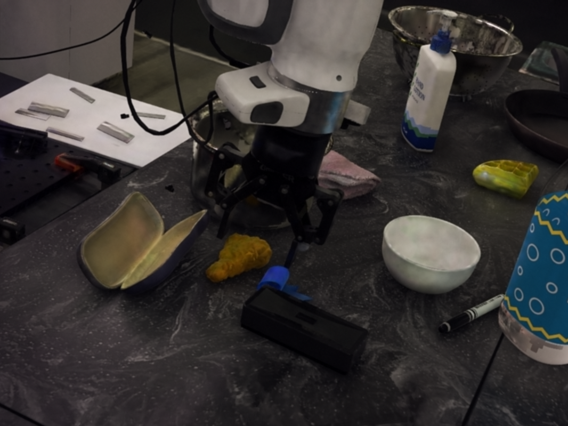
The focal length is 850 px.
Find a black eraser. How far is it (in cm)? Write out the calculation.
Position in the image: (277, 309)
Opposite edges: (244, 301), (361, 354)
Apparent span = √((361 - 244)² + (354 - 301)²) = 128 px
Actual span ≈ 12.7 cm
Depth = focal length · actual span / apparent span = 850 · 12.7 / 128 = 84.3 cm
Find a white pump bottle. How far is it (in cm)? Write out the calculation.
Position in the image: (418, 127)
Opposite edges: (416, 150), (447, 10)
Apparent span = √((447 - 416)² + (150 - 10)²) = 143 px
Actual span ≈ 21.4 cm
Depth = focal length · actual span / apparent span = 850 · 21.4 / 143 = 127.2 cm
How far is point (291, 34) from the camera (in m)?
0.784
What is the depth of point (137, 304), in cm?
85.6
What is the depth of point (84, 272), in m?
0.839
